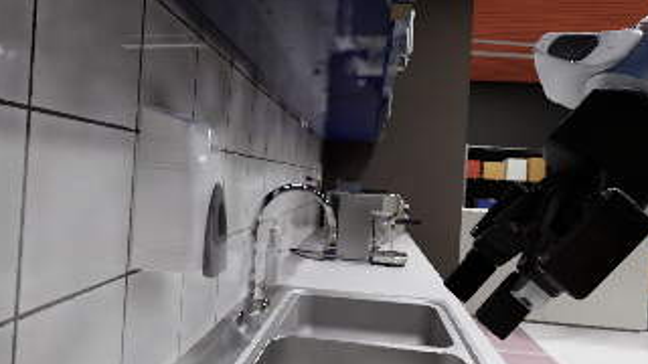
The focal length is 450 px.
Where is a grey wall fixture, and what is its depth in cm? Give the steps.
Position in the image: (217, 207)
Opposite edges: (214, 184), (214, 276)
Size in pixels = 276 − 184 = 92 px
True size ≈ 13.7 cm
Distance = focal length × true size / size in pixels = 450 × 13.7 / 92 = 67.0 cm
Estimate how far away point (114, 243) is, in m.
0.591
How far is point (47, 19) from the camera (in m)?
0.445
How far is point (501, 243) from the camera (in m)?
0.337
